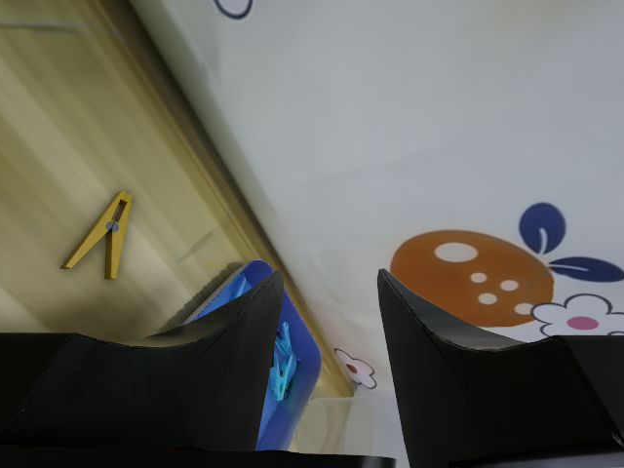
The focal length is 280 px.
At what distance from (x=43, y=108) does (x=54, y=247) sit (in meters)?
0.103

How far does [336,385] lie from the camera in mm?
460

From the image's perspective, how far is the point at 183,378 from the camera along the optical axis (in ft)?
0.202

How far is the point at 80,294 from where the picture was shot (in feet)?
0.712

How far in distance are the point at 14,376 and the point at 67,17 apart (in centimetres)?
32.8

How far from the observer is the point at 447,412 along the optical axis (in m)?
0.062

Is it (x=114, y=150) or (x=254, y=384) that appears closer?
(x=254, y=384)

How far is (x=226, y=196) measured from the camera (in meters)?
0.343

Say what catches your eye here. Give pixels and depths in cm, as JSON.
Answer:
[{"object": "blue clip", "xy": [282, 341], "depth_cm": 35.0}, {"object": "yellow peg", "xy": [117, 236], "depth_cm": 23.2}]

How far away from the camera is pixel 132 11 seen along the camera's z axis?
28.7cm

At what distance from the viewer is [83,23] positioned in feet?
0.820

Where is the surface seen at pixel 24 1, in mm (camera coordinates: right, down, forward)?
(-213, -173, 221)

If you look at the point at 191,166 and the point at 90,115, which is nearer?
the point at 90,115

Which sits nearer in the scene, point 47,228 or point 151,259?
point 47,228

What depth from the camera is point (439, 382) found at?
6.6 cm

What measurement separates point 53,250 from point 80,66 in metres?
0.153

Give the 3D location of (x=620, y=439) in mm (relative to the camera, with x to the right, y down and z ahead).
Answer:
(28, 19, 24)

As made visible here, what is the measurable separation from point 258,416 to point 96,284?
18.7 centimetres
